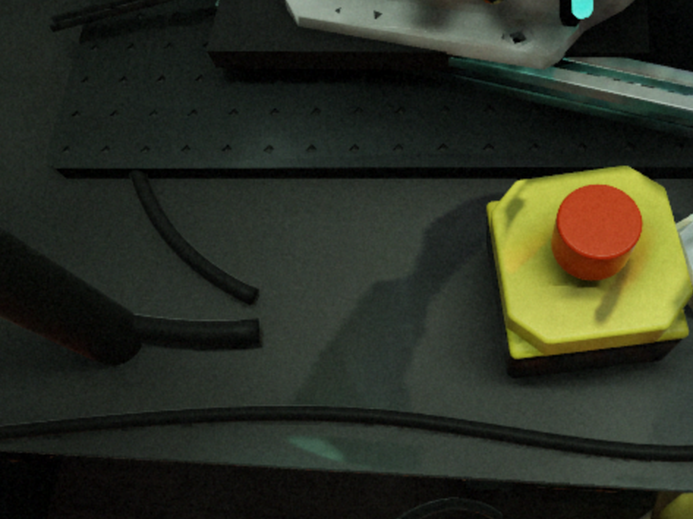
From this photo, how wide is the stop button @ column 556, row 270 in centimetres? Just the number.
8.2

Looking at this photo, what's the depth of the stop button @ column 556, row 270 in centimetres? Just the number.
28.9

